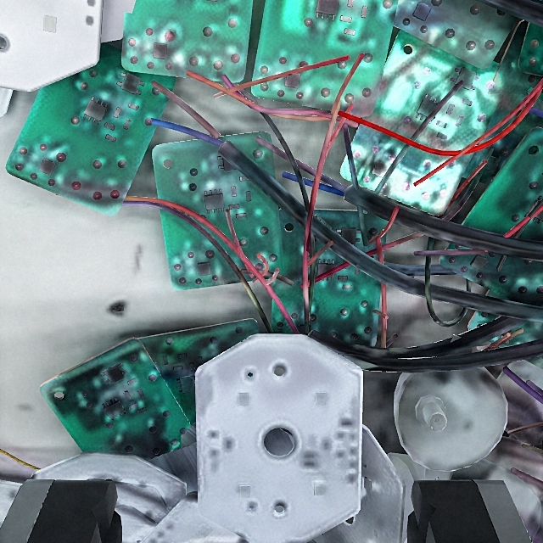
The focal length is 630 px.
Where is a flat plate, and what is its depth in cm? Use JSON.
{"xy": [323, 401], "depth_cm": 17.0}
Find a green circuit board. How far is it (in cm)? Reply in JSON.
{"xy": [537, 209], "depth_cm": 15.1}
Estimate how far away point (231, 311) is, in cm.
19.2
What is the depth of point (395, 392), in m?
0.19
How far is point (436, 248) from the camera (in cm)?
18.6
